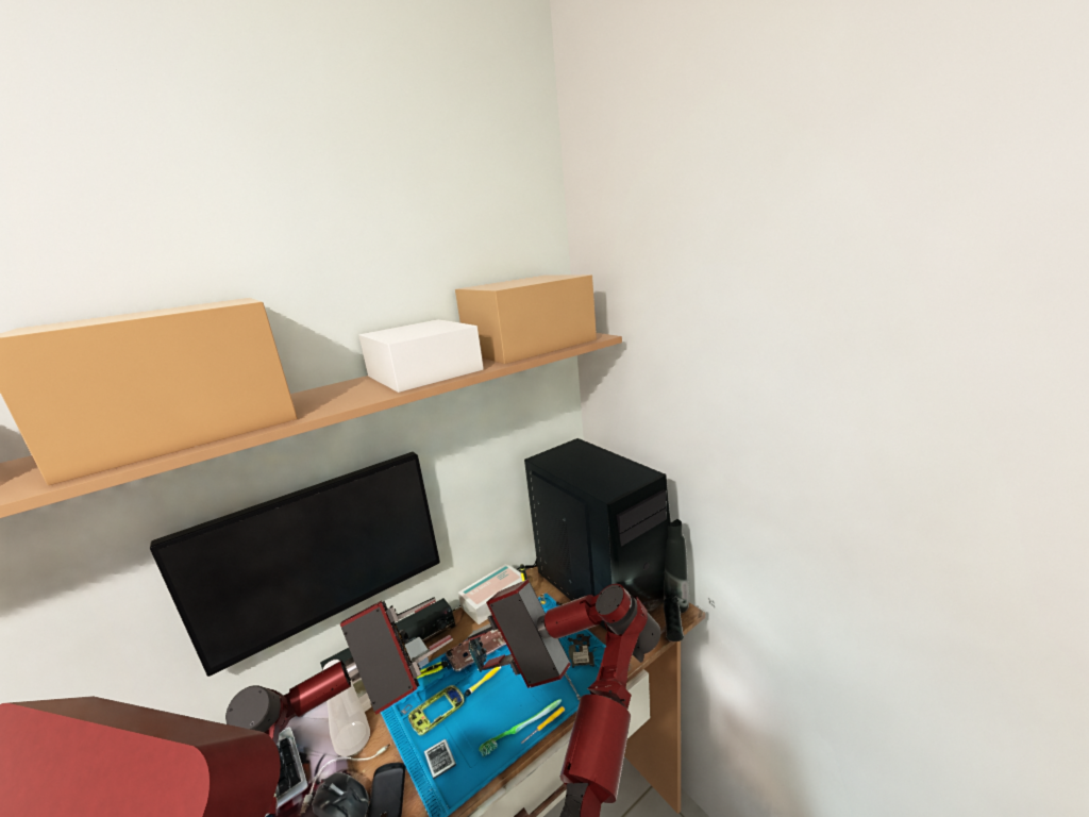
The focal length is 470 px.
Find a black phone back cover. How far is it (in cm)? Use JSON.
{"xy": [390, 794], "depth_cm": 82.9}
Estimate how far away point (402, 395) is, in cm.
84.5
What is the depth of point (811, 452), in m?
0.88
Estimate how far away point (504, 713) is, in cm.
95.5
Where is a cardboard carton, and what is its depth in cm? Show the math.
Position in the image: (233, 381)
Edges: (124, 314), (162, 455)
Size in the image = √((162 - 124)² + (455 - 314)²) = 146 px
Actual size ≈ 20.1 cm
Depth = focal length · actual size / size in the image = 470 · 20.1 / 146 = 64.7 cm
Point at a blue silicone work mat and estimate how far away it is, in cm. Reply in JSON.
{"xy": [463, 728], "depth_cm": 93.4}
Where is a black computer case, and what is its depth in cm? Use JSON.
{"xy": [586, 547], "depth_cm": 108.3}
